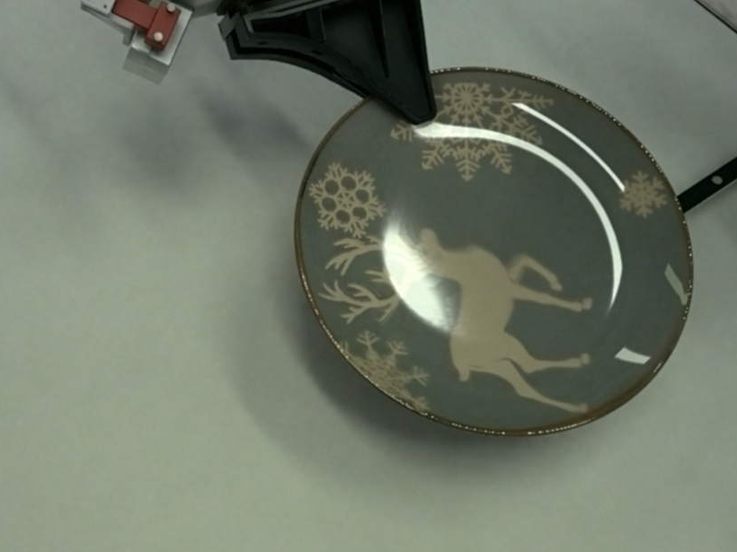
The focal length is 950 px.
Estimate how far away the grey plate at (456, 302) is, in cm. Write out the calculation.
Real span ≈ 21.7 cm
Opposite edges: (310, 160), (677, 343)
Span in the image = √((677 − 310)² + (343 − 160)²) = 410 px
Depth = focal length × real span / span in the image = 950 × 21.7 / 410 = 50.3 cm
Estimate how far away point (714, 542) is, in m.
0.52
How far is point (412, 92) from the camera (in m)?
0.54
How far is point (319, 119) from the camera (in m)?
0.67
